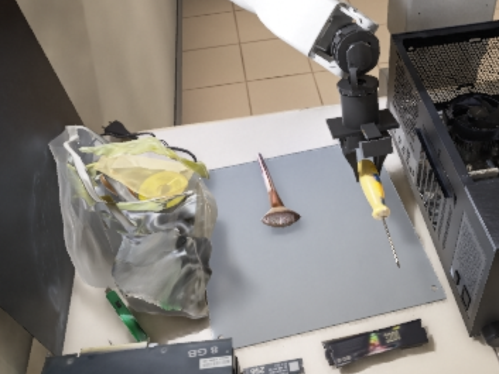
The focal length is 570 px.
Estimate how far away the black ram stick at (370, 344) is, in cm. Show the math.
Real span ≈ 13.1 cm
Opposite edges: (331, 356), (425, 329)
Span in pixels = √((425 - 331)² + (356 - 329)²) = 98 px
Distance = focal length × real span / span in pixels = 570 × 13.1 / 98 = 76.2 cm
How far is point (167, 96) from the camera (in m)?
2.305
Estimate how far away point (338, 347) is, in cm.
75.3
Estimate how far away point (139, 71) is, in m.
1.822
